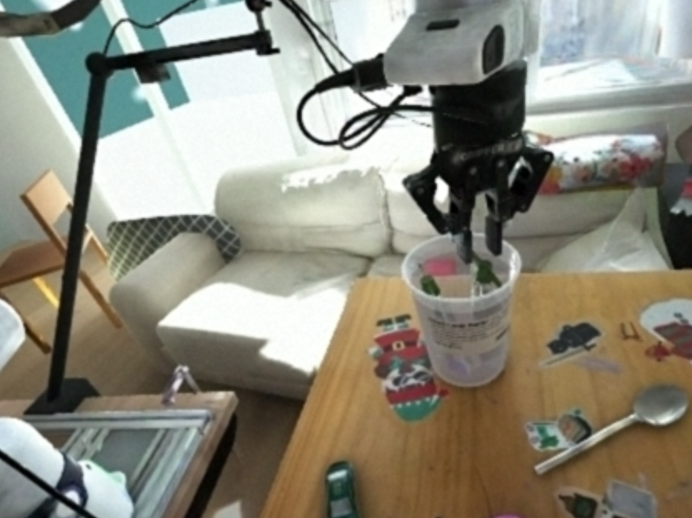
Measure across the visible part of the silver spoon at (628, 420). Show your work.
Real span ≈ 16.1 cm
Opposite edges: (535, 467), (685, 392)
Span in the image = √((685 - 535)² + (467 - 392)²) = 168 px
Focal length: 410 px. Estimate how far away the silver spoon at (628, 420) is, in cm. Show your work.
Distance from the camera = focal length × real span / span in the image = 410 × 16.1 / 168 = 39.3 cm
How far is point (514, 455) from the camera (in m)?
0.38
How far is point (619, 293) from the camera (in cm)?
52.9
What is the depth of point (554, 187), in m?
1.44
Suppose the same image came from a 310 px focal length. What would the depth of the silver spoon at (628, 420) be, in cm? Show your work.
Distance from the camera = focal length × real span / span in the image = 310 × 16.1 / 168 = 29.7 cm
